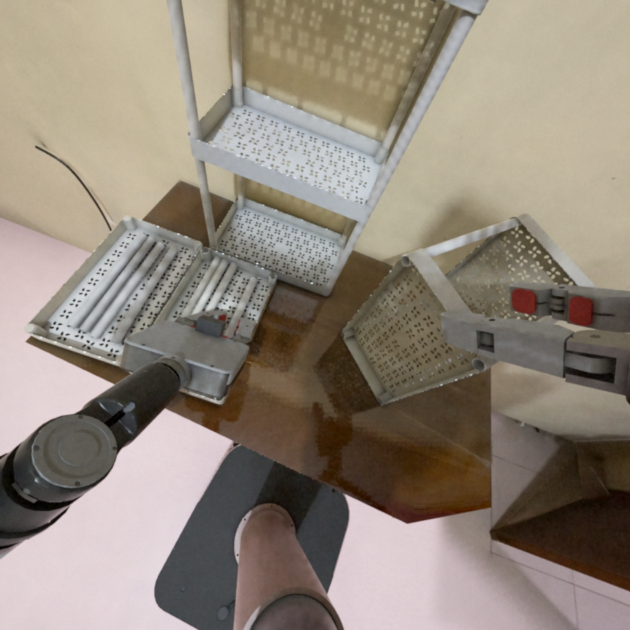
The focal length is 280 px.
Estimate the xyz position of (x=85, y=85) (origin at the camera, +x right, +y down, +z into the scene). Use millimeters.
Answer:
(-536, -536, 650)

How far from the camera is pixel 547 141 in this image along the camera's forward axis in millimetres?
473

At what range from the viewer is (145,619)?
919 mm

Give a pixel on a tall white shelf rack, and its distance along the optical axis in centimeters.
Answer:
(291, 186), 46.5 centimeters

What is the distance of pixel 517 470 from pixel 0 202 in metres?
2.786

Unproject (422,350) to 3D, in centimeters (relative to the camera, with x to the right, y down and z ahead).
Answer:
(19.1, 6.3, 49.3)

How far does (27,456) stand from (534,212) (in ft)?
2.680

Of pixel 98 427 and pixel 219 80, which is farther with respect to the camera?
pixel 219 80

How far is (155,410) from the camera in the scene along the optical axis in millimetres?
274

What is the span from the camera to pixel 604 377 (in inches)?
8.32

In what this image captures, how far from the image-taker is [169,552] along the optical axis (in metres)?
1.001

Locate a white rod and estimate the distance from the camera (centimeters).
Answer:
(232,326), 61.6 centimeters

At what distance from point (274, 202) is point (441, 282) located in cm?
54.4

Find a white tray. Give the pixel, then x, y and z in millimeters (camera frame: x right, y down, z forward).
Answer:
[210,256], at (-260, -144, 687)

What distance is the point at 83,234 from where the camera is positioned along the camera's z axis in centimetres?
127.0

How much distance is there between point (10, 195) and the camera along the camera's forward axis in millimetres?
1181

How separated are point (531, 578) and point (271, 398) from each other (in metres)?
1.559

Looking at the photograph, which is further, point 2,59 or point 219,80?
point 2,59

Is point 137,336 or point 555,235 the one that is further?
point 555,235

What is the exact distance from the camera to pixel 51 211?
46.77 inches
